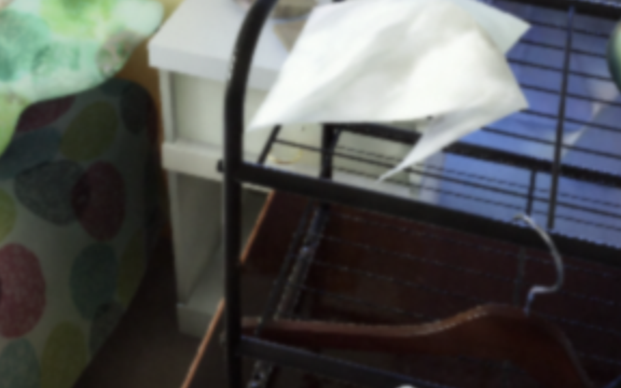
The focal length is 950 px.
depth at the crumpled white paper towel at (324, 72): 65.2 centimeters
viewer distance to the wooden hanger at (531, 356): 63.7 centimeters
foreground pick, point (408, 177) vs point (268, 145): point (268, 145)
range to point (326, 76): 64.8 centimeters
